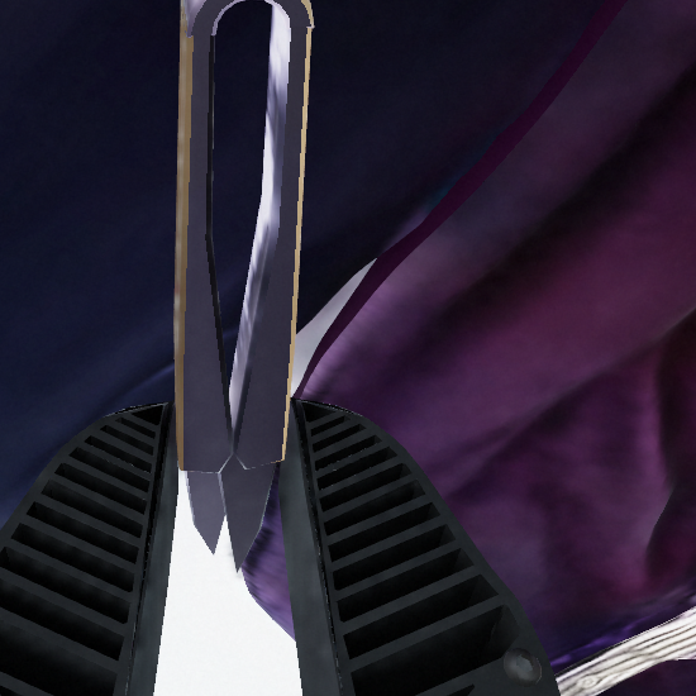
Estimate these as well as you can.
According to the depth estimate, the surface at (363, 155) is 247 millimeters from the camera.
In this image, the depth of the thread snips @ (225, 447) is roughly 117 millimeters.
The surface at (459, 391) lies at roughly 309 millimeters from the camera.
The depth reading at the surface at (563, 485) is 356 millimeters.
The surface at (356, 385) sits 316 millimeters from the camera.
